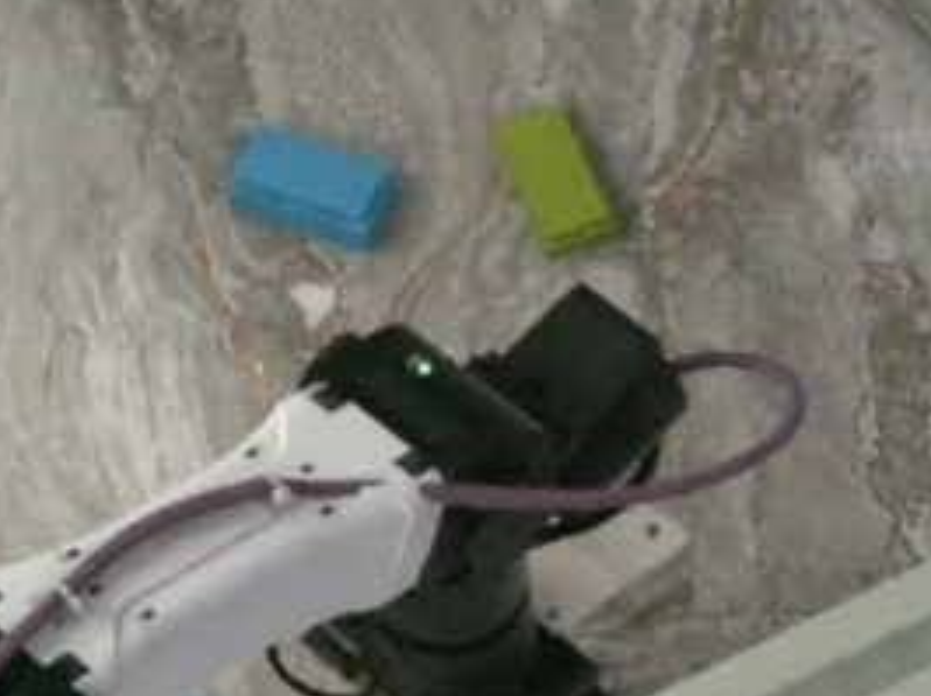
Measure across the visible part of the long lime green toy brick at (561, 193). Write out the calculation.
Real size ≈ 6.3 cm
Endpoints: (526, 115), (585, 248)
Size in the image = √((585 − 526)² + (248 − 115)²) = 145 px
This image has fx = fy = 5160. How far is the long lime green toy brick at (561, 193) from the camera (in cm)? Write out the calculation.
Depth = focal length × real size / size in the image = 5160 × 6.3 / 145 = 224.2 cm
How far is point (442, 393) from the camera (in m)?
1.73
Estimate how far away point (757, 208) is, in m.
2.13
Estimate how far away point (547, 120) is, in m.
2.14
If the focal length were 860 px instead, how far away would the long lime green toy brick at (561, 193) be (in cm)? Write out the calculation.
Depth = focal length × real size / size in the image = 860 × 6.3 / 145 = 37.4 cm
